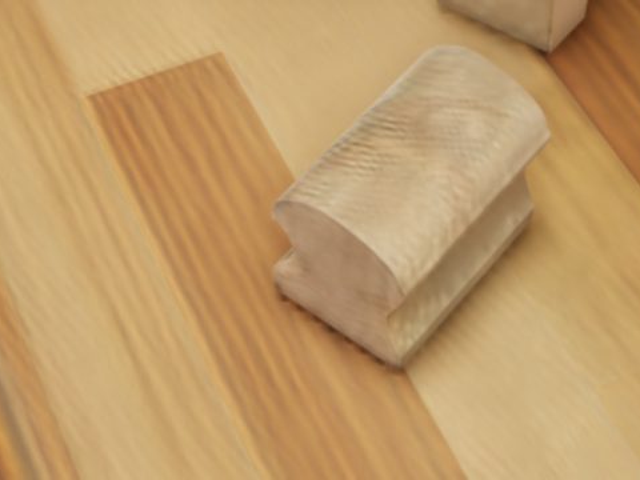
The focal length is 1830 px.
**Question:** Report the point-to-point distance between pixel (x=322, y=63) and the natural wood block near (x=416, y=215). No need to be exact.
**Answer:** 8 centimetres.

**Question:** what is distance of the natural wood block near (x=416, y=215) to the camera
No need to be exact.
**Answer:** 32 centimetres.

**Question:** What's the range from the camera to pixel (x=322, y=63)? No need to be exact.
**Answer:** 39 centimetres.

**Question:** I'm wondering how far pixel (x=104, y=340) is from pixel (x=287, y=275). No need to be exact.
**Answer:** 4 centimetres.

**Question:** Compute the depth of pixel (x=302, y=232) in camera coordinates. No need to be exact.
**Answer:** 33 centimetres.

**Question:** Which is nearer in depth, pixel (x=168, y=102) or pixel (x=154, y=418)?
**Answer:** Pixel (x=154, y=418).

